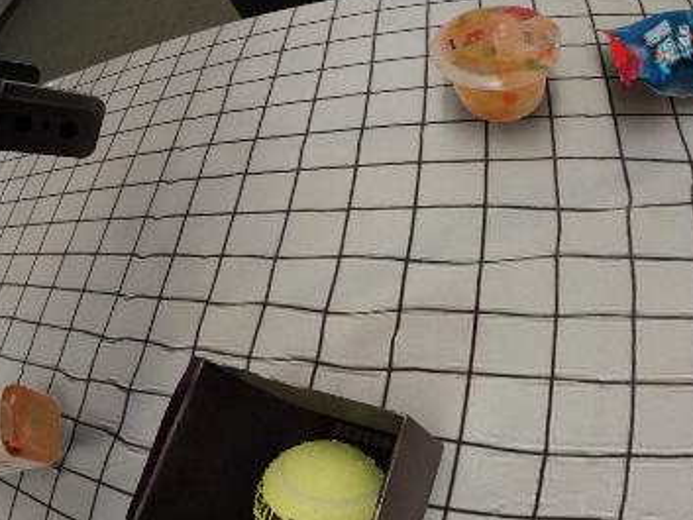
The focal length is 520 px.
Tell me how far into the scene pixel (684, 104) sits, measured from the camera. Use a full sentence.
Pixel (684, 104) lies at roughly 31 cm from the camera.
Checking: how far is the yellow tennis ball at (309, 505) from my camera right now? Use a full sentence.
Judging by eye, the yellow tennis ball at (309, 505) is 21 cm from the camera.
Give me the depth of pixel (236, 260). Use a full sentence.
The estimated depth of pixel (236, 260) from the camera is 37 cm.
With the black box at (216, 456) as zero, what's the depth of the orange fruit jelly cup at (503, 44)? Use a full sentence.
The depth gap between the black box at (216, 456) and the farther orange fruit jelly cup at (503, 44) is 8 cm.
Which is at less depth: pixel (287, 22) or pixel (580, 189)? Use a full sentence.
Depth-wise, of pixel (287, 22) and pixel (580, 189), the nearer is pixel (580, 189).
what is distance of pixel (158, 57) to the camera
Use a full sentence.
From where the picture was taken, pixel (158, 57) is about 56 cm away.
